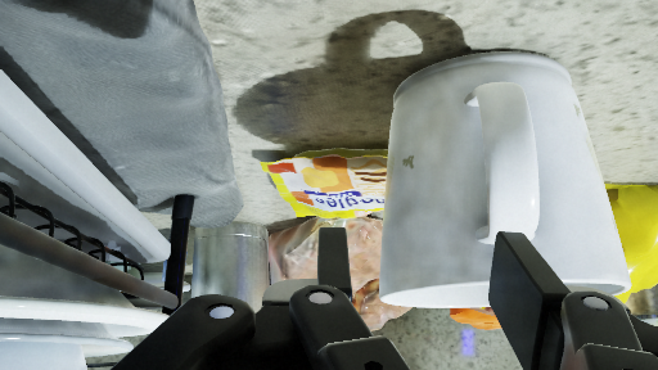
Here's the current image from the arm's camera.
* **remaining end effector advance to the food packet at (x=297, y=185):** 23 centimeters
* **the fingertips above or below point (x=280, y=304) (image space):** above
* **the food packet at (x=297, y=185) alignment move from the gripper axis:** left 4 centimeters, then down 6 centimeters
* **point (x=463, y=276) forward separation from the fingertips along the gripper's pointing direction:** 5 centimeters
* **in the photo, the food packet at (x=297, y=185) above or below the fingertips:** above
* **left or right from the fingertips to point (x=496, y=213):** right
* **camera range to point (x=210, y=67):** 27 centimeters
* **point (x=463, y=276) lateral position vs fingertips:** right 3 centimeters
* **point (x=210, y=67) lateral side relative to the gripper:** left
